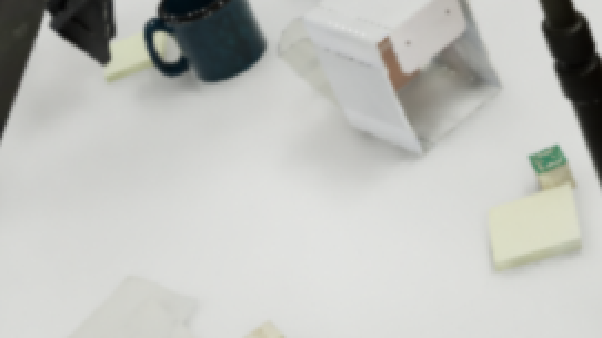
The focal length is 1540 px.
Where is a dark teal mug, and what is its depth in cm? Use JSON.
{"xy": [229, 45], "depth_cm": 173.2}
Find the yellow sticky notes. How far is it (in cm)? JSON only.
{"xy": [549, 221], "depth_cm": 133.2}
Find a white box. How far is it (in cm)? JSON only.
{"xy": [407, 65], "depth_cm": 144.6}
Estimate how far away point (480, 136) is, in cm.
148.5
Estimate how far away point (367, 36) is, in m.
1.433
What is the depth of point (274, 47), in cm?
177.4
